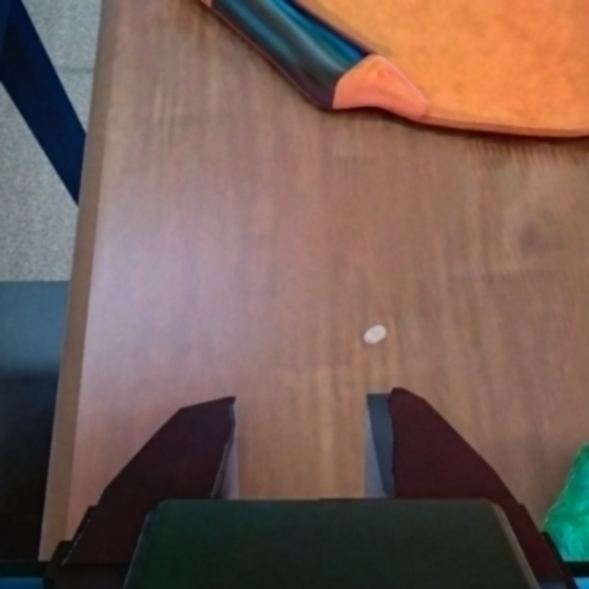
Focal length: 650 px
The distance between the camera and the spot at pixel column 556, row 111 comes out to 185 mm.
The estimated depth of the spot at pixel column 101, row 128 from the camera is 186 mm.
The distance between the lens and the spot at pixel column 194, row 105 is 189 mm.
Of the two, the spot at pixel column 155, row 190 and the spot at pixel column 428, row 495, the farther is the spot at pixel column 155, row 190.
